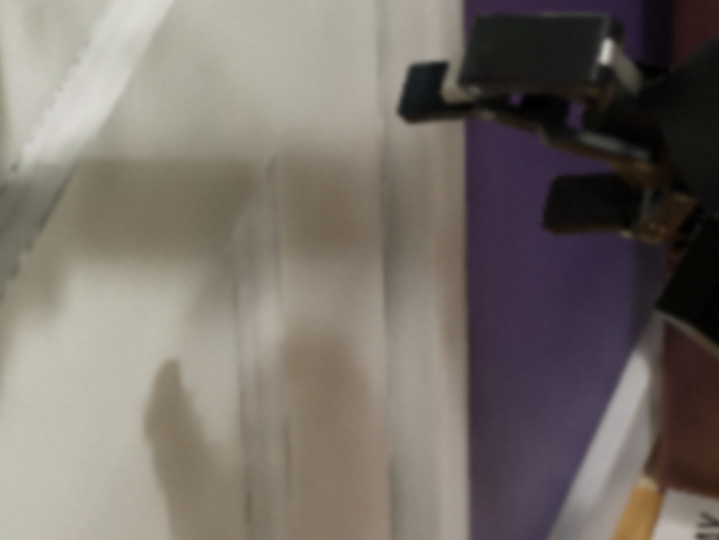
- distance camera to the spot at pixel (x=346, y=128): 2.19m
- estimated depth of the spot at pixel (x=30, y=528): 1.91m
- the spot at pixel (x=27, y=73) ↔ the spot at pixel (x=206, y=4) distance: 0.14m
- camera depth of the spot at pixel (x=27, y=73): 1.82m
